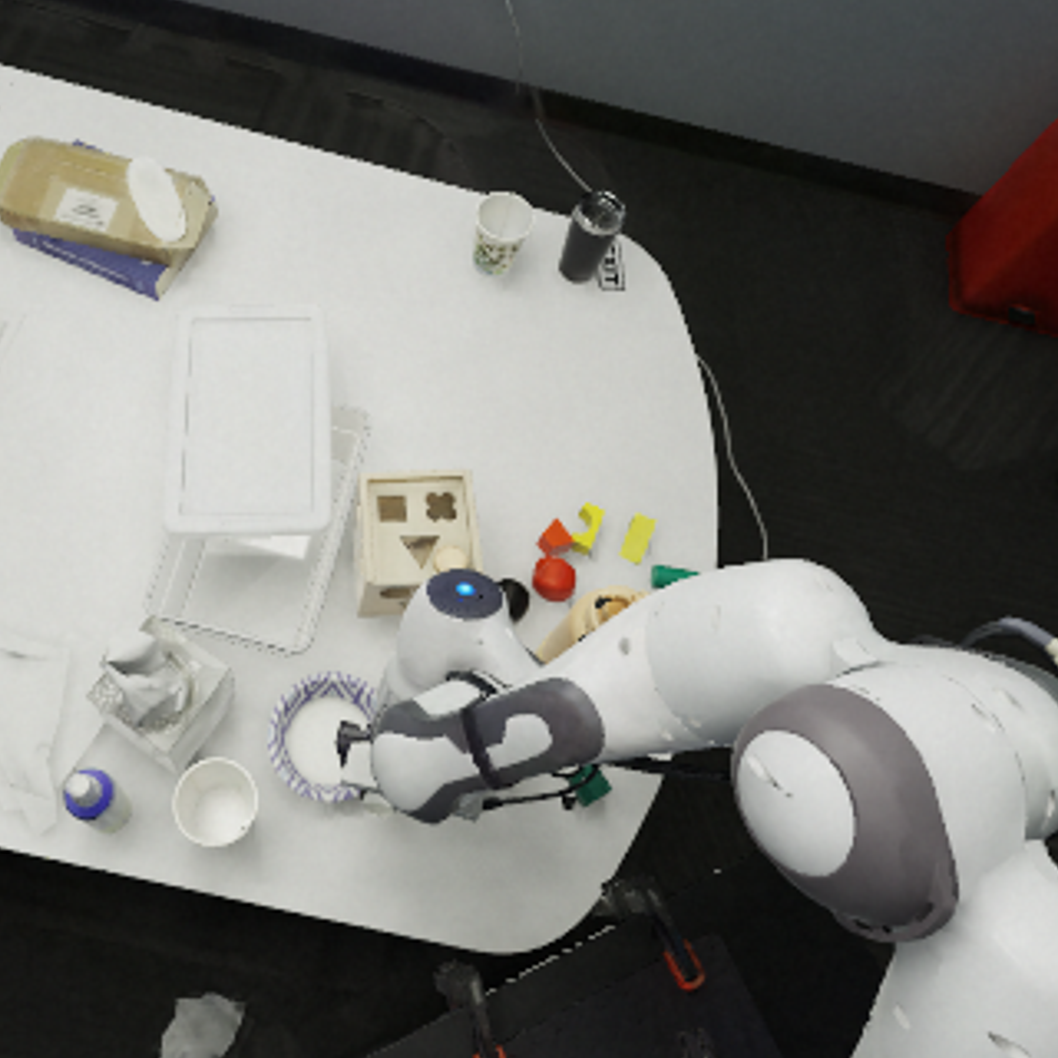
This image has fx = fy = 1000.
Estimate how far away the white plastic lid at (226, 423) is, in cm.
124.4
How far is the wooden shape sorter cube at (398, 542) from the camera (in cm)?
120.2
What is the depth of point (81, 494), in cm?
131.5
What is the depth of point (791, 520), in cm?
217.7
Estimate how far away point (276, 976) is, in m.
1.689
